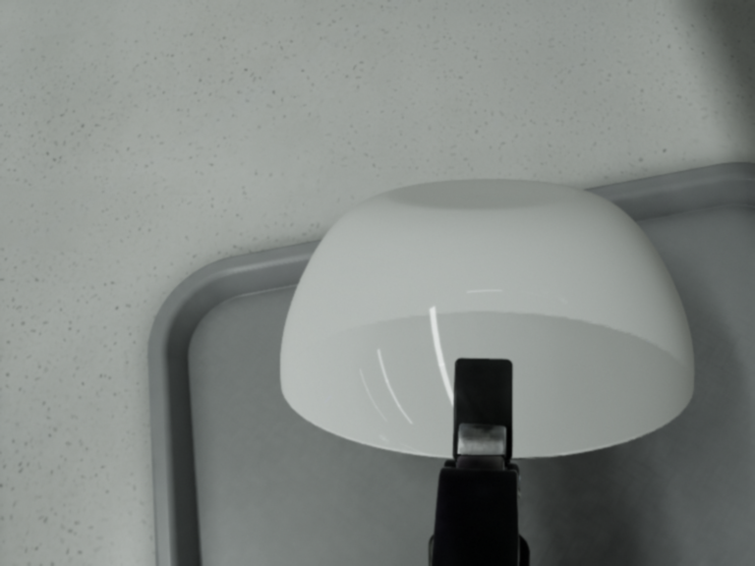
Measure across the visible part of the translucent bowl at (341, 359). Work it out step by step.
Real size ≈ 17.5 cm
Opposite edges: (286, 319), (687, 319)
Size in pixels = 687 - 286 = 401 px
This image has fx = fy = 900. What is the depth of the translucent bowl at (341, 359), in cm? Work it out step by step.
Distance from the camera = focal length × real size / size in pixels = 900 × 17.5 / 401 = 39.3 cm
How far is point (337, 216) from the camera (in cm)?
58.3
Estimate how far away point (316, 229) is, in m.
0.581
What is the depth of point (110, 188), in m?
0.612
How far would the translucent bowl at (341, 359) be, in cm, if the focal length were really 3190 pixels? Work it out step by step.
Distance from the camera = focal length × real size / size in pixels = 3190 × 17.5 / 401 = 139.2 cm
